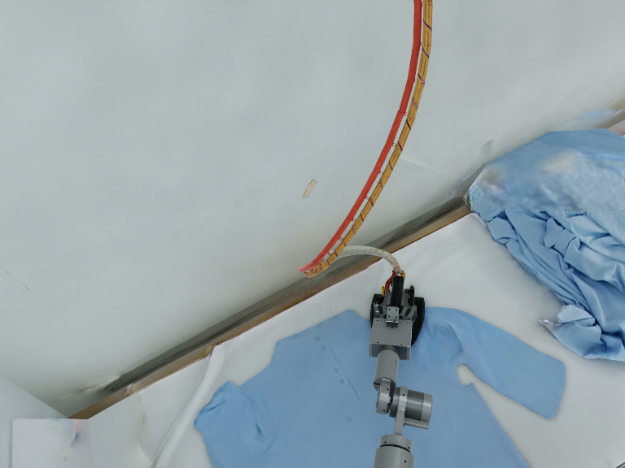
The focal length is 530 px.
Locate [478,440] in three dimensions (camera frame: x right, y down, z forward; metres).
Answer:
(0.380, 0.473, 1.218)

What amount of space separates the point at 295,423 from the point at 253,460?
0.420 ft

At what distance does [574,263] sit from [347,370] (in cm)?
64.4

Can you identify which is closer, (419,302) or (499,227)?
(419,302)

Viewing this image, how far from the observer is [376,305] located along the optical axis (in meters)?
1.312

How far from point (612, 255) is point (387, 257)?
1.808 feet

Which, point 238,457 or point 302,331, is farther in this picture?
point 302,331

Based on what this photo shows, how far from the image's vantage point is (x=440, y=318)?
1407 mm

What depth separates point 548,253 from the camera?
55.50 inches

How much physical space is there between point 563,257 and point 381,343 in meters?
0.567

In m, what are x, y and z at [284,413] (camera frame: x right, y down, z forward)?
(-0.069, 0.442, 1.313)

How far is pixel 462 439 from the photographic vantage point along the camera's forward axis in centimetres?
122.4

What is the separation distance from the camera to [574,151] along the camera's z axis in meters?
1.531

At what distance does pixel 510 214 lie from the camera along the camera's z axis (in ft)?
4.926

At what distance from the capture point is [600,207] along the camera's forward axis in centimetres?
138.0

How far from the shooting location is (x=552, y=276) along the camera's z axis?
4.574ft

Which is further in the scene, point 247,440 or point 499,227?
point 499,227
